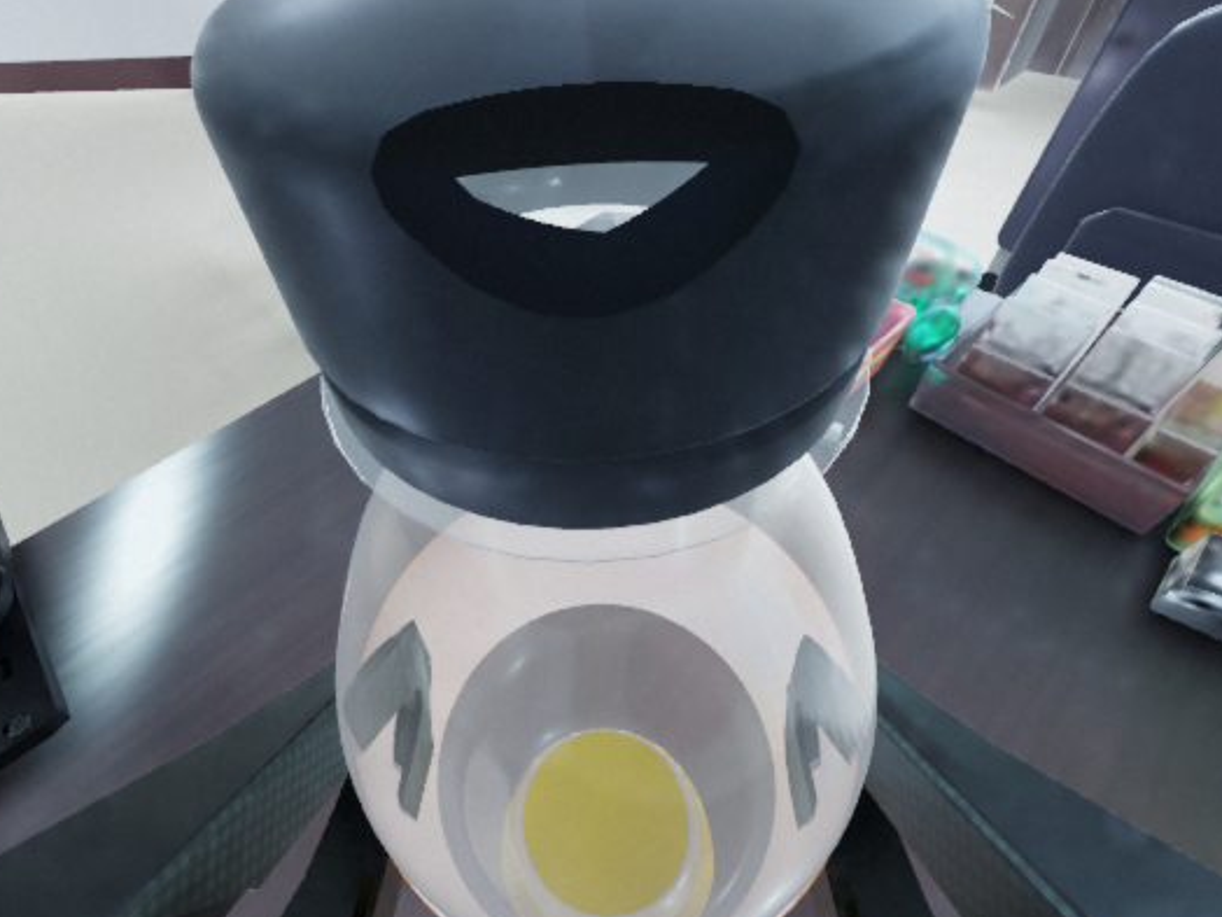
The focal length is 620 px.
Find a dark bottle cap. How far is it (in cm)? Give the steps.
Location: (733, 3)
Endpoints: (236, 196), (948, 154)
Size in pixels = √((948 − 236)² + (196 − 154)²) = 713 px
Physical size ≈ 2.1 cm
Distance = focal length × physical size / size in pixels = 620 × 2.1 / 713 = 1.8 cm
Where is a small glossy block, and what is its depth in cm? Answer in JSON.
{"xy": [1211, 591], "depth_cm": 30.1}
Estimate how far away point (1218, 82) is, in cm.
57.3
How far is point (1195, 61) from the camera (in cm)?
58.5
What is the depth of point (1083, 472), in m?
0.359
